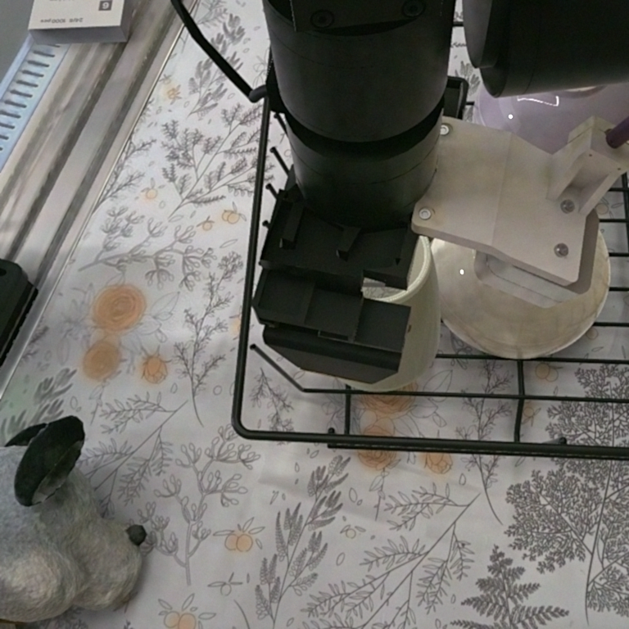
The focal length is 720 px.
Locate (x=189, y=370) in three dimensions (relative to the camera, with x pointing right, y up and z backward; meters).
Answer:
(-0.087, -0.039, -0.506)

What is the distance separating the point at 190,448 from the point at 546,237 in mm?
292

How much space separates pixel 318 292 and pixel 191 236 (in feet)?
0.89

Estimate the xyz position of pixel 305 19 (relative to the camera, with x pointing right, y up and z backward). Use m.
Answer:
(-0.002, 0.070, -0.171)

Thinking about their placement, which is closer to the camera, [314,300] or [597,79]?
[597,79]

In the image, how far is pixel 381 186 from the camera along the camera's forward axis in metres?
0.26

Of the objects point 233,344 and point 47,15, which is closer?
point 233,344

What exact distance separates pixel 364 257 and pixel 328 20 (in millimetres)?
125

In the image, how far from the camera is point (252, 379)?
1.640 ft

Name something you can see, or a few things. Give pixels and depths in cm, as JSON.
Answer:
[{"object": "black wire dish rack", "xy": [549, 450], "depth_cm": 34.9}]

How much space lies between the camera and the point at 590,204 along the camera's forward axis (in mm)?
289

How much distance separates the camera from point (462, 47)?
23.39 inches

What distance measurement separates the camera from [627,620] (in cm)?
42.5

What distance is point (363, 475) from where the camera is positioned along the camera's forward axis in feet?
1.54

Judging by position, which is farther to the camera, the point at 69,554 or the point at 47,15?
the point at 47,15

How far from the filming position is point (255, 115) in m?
0.58

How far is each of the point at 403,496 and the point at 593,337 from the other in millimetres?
169

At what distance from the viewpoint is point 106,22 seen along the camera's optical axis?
1.996 feet
